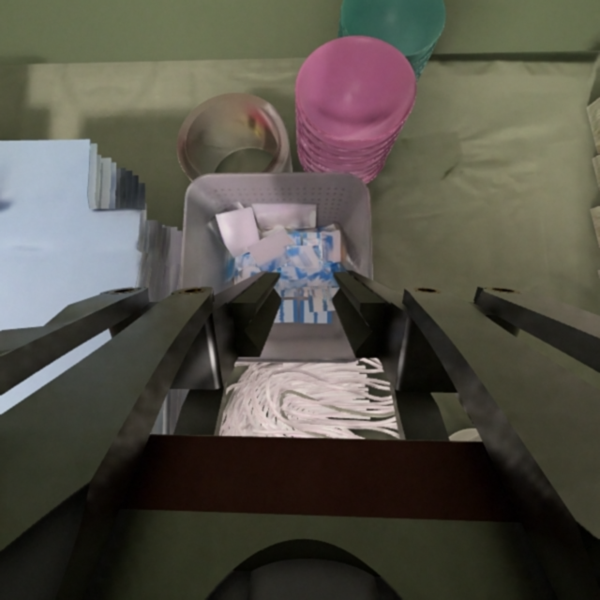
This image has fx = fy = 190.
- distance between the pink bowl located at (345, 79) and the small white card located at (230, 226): 15 centimeters
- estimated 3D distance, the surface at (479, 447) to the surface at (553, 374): 1 centimeter
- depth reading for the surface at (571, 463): 1 centimeter
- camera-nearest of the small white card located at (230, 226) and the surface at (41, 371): the surface at (41, 371)
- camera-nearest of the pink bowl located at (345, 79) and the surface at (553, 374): the surface at (553, 374)
